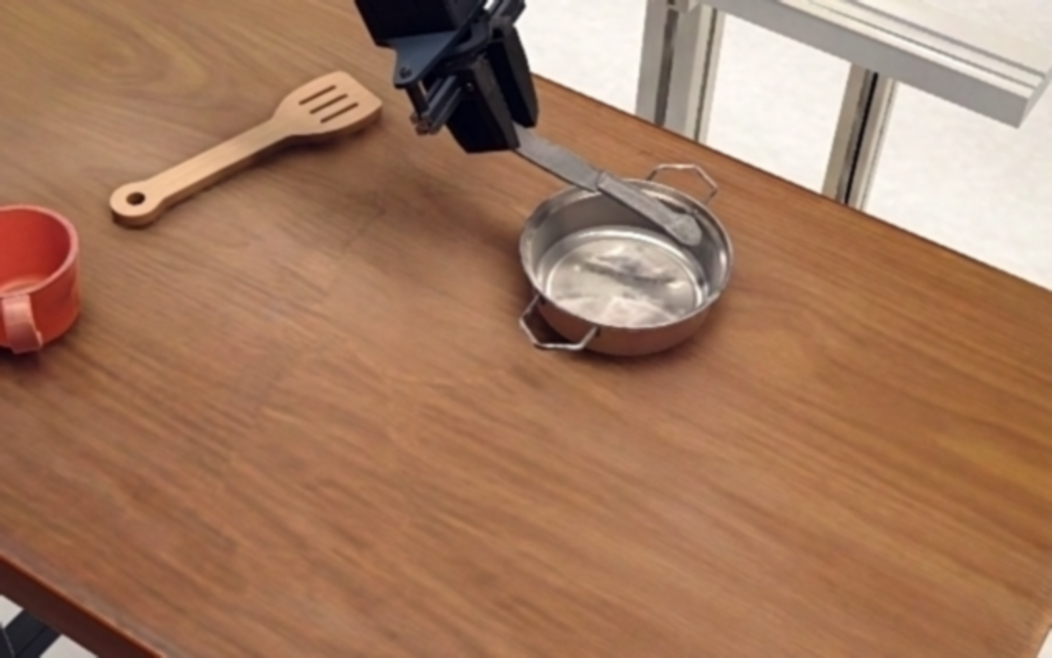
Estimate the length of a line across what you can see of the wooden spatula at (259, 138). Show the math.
True size ~ 15.2 cm
Edges: (110, 204), (369, 90)
Apparent size = sqrt((369 - 110)**2 + (204 - 90)**2) = 283 px
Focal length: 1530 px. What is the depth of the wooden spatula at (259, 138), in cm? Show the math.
Distance from the camera = focal length * true size / apparent size = 1530 * 15.2 / 283 = 82.2 cm
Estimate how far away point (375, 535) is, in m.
0.636
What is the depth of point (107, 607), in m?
0.609
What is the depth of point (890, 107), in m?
1.420
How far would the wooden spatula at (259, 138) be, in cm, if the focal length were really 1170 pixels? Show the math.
Distance from the camera = focal length * true size / apparent size = 1170 * 15.2 / 283 = 62.8 cm
